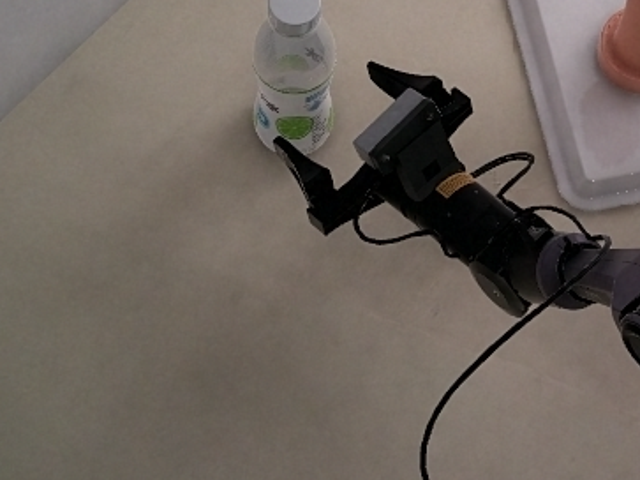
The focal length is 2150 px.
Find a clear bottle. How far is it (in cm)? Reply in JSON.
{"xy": [302, 101], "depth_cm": 174.0}
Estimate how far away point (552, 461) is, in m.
1.75
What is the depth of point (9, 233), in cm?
178.9
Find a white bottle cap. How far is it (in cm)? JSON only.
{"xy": [291, 2], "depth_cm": 165.0}
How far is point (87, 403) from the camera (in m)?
1.74
